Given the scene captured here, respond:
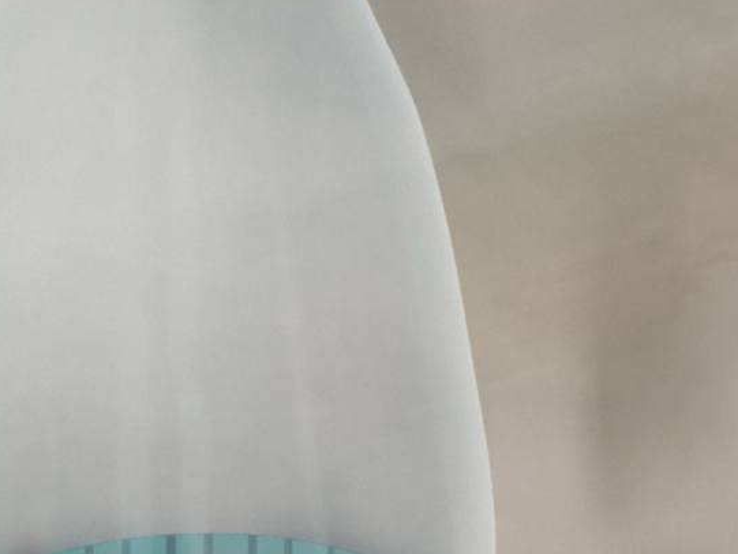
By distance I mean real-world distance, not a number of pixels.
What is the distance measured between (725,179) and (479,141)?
0.100 ft

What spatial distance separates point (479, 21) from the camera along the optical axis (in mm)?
163

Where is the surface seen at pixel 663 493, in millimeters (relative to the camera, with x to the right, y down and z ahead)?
(37, 27, 179)

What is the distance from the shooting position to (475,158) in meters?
0.17

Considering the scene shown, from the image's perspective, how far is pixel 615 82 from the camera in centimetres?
16.6

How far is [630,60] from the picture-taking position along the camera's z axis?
0.545 ft

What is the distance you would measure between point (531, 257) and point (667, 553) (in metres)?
0.04

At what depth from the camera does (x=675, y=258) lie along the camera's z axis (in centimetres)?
17.2

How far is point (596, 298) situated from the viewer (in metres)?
0.17

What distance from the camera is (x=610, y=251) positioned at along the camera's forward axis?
171mm

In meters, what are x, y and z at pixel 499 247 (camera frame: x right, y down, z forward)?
(0.016, -0.004, 0.170)

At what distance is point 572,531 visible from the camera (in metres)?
0.18
